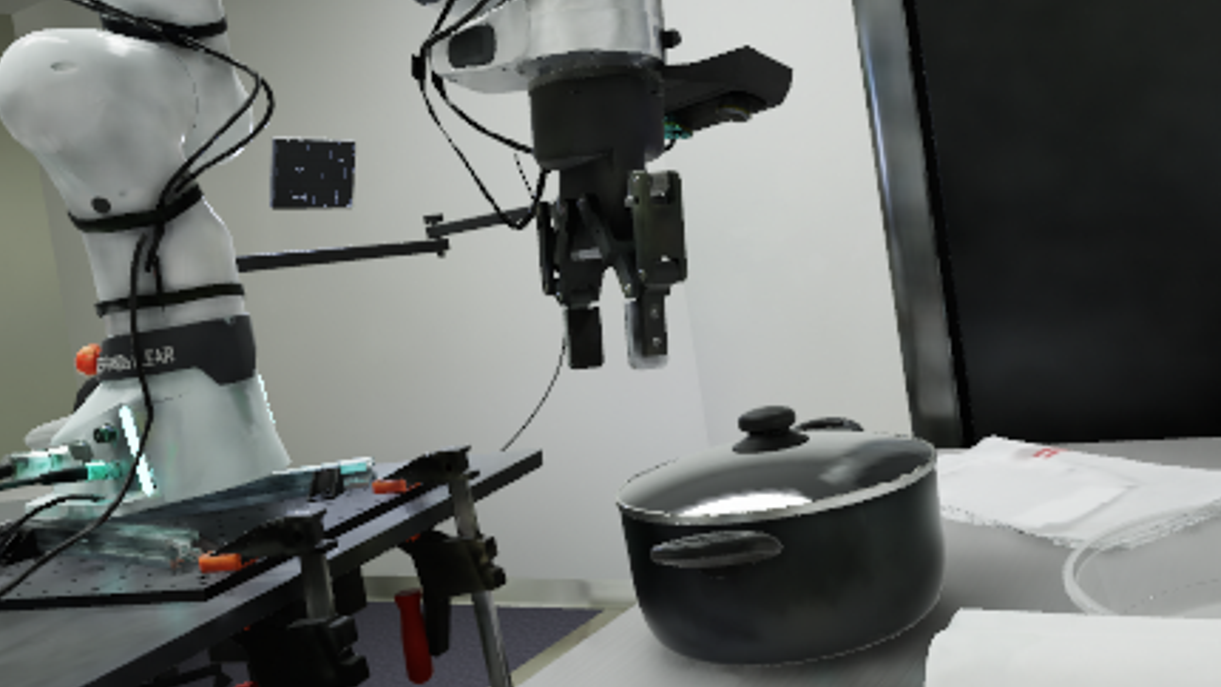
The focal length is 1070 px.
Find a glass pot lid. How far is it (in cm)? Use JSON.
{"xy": [742, 475], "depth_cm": 75.3}
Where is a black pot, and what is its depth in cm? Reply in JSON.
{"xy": [725, 572], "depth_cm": 68.7}
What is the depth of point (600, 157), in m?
0.582
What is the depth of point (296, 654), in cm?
76.7
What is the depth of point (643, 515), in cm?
74.6
